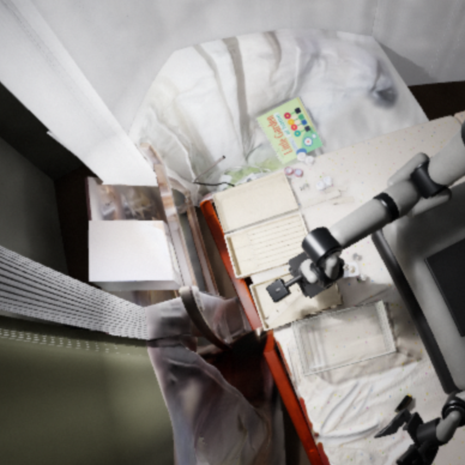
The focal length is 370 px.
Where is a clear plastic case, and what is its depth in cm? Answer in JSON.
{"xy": [368, 321], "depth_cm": 87.8}
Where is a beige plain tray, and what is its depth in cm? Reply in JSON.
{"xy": [251, 195], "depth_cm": 106.5}
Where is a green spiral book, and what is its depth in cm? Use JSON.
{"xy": [296, 125], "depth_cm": 112.2}
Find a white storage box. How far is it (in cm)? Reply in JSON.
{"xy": [121, 249], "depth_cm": 71.5}
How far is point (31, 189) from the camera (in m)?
1.53
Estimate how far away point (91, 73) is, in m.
0.57
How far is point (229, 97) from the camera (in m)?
0.93
